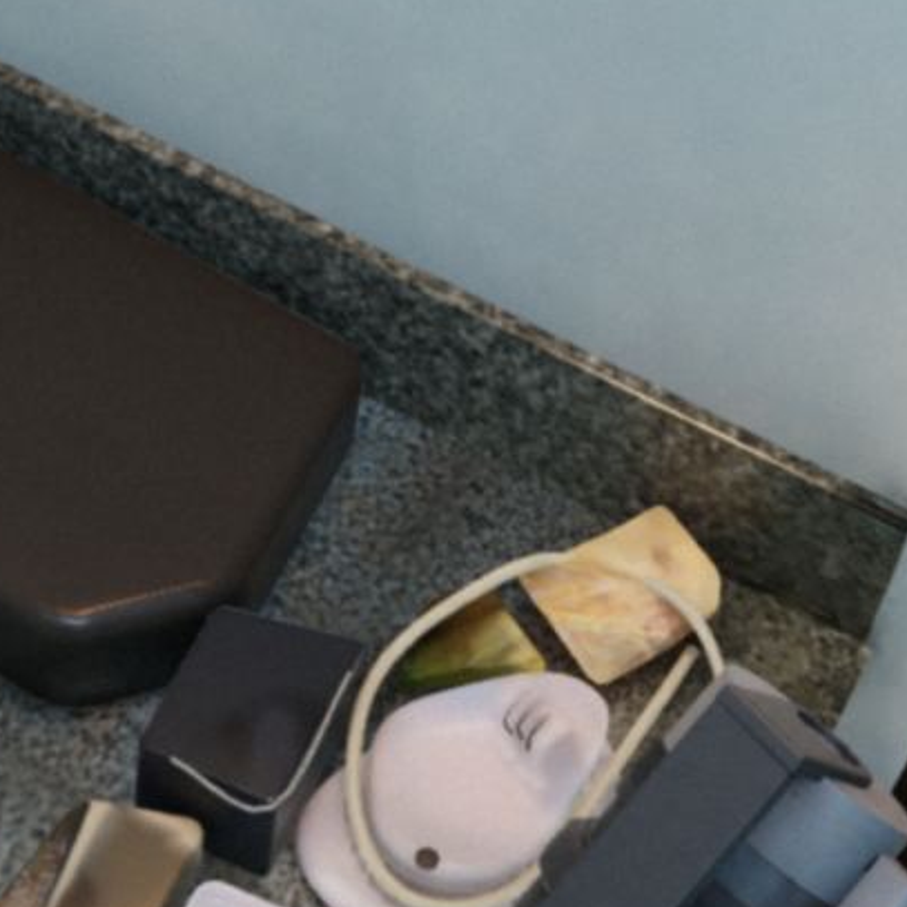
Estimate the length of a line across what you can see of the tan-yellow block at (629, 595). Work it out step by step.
True size: about 6.5 cm
Opposite edges: (597, 537), (661, 652)
Apparent size = sqrt((661 - 597)^2 + (652 - 537)^2) = 132 px
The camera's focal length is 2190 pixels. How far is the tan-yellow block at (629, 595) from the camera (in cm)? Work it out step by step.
Distance from the camera = focal length * true size / apparent size = 2190 * 6.5 / 132 = 107.8 cm
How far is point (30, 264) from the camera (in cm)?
113.6
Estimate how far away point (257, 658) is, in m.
0.991
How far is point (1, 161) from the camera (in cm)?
118.5
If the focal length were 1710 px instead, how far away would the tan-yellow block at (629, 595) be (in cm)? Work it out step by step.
Distance from the camera = focal length * true size / apparent size = 1710 * 6.5 / 132 = 84.2 cm
